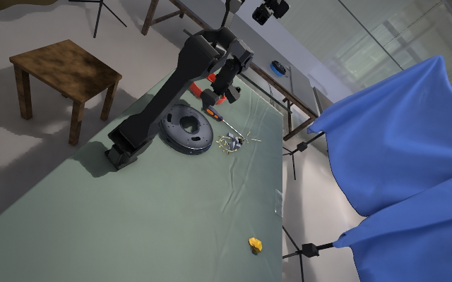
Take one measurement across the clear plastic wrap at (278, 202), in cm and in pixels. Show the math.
Real size ≈ 10.6 cm
Edges: (278, 214), (279, 191)
Size in the image = sqrt((279 - 278)^2 + (214 - 191)^2) = 23 px
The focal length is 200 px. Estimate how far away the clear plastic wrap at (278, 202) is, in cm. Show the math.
Distance from the camera = focal length * real size / size in the image = 200 * 10.6 / 23 = 92.2 cm
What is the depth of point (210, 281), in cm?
53.2
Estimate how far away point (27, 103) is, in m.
1.095
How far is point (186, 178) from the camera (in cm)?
67.2
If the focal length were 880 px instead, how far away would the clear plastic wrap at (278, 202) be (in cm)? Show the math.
Distance from the camera = focal length * real size / size in the image = 880 * 10.6 / 23 = 405.6 cm
